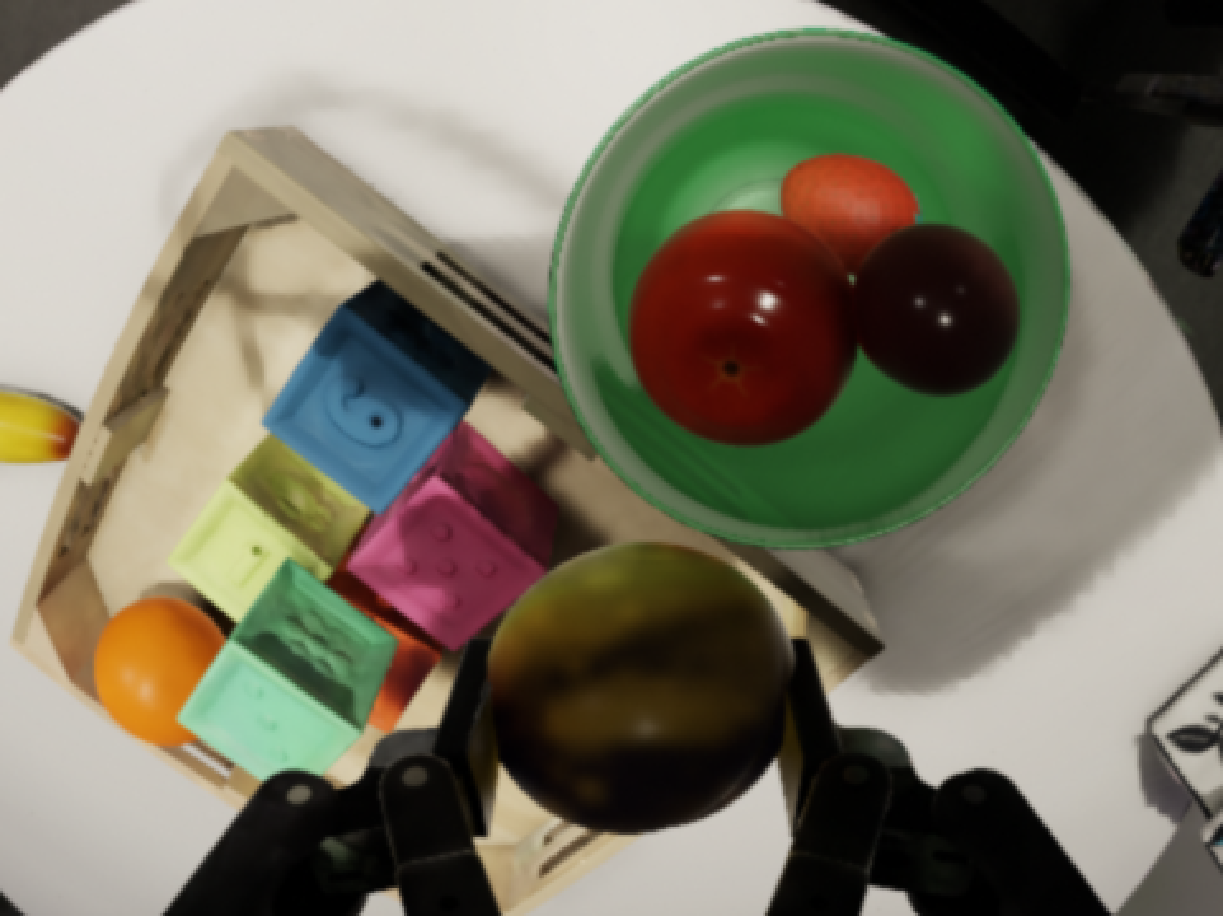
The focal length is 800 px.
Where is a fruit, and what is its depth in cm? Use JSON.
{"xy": [647, 642], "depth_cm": 13.1}
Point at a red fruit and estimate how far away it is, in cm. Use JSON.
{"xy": [741, 332], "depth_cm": 22.1}
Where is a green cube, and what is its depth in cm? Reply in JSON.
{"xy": [263, 688], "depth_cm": 23.8}
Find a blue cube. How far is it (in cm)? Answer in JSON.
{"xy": [387, 400], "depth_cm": 25.1}
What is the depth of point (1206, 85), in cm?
30.2
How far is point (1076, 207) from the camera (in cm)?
27.6
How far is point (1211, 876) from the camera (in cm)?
82.7
